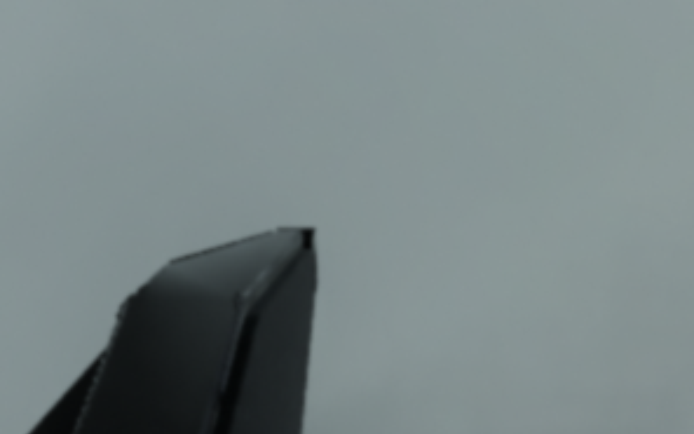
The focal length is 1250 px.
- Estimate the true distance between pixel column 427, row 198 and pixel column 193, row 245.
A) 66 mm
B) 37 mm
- B) 37 mm
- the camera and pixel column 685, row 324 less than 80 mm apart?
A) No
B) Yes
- A) No
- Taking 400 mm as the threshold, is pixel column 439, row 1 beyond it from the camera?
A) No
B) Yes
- A) No
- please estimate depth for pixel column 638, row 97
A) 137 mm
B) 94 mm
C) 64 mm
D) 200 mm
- D) 200 mm
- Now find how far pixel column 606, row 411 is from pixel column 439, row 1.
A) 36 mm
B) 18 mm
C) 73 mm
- C) 73 mm
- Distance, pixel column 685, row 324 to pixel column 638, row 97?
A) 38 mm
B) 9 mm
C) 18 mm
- A) 38 mm
